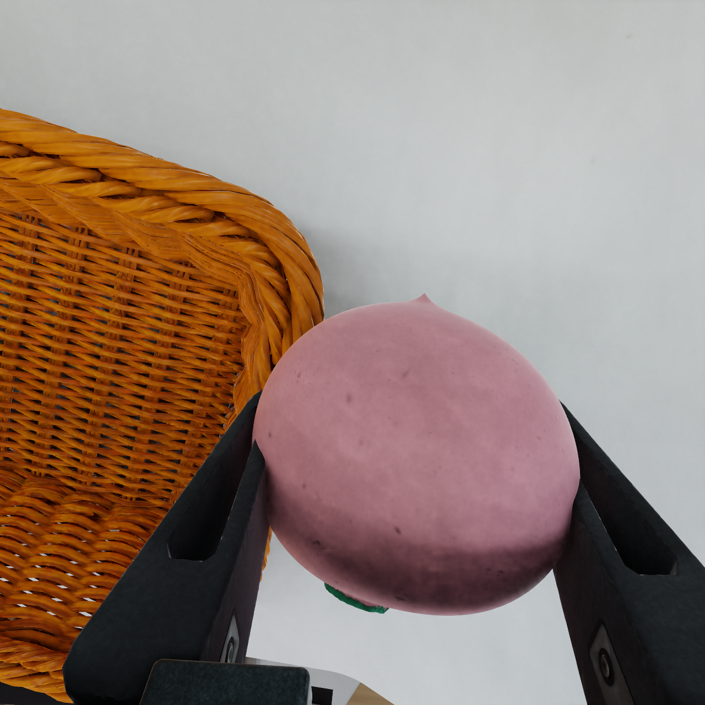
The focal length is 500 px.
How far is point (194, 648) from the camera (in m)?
0.06
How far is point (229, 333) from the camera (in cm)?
21.6
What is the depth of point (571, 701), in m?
0.28
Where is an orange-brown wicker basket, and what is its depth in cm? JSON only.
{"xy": [199, 239], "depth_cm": 16.2}
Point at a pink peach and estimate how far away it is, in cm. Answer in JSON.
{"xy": [433, 444], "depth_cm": 7.8}
